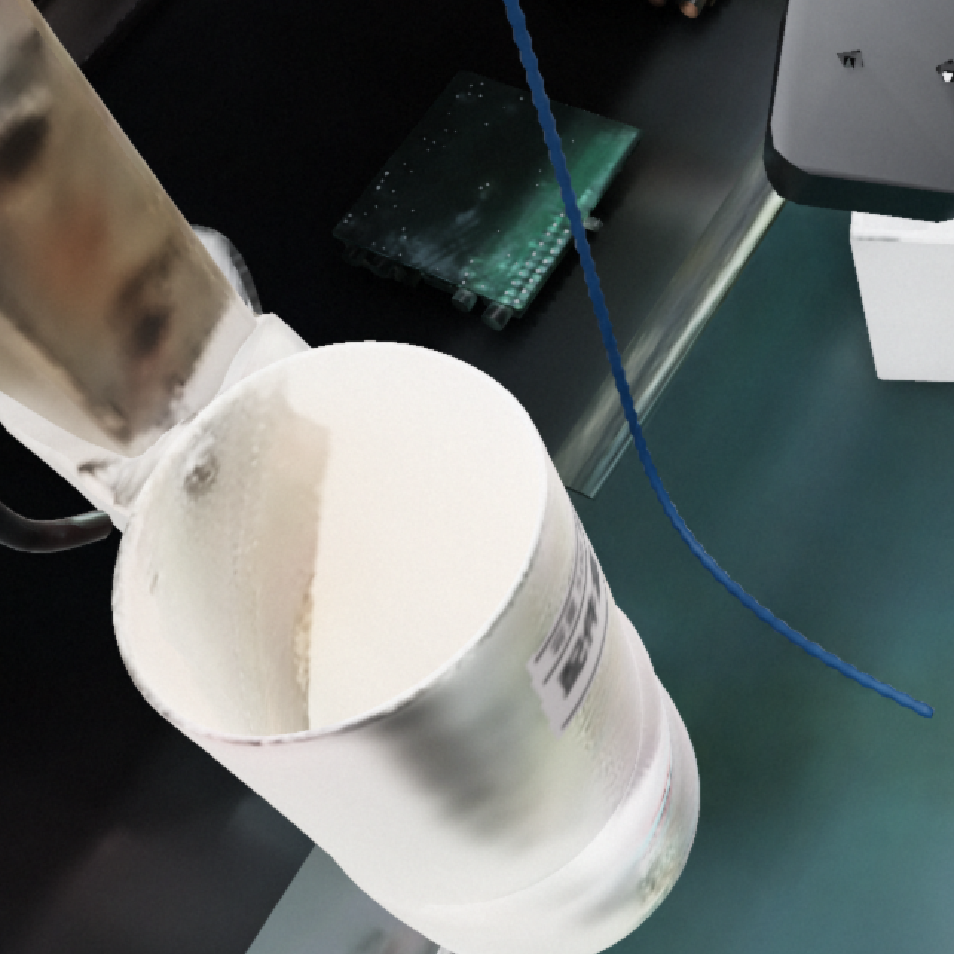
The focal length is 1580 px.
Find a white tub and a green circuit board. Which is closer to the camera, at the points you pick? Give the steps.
White tub: at (363, 604), depth ≈ 34.8 cm
Green circuit board: at (477, 235), depth ≈ 60.0 cm
Depths: 34.8 < 60.0
Answer: white tub
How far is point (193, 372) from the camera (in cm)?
28.8
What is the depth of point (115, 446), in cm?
28.1
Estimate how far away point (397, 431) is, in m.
0.308
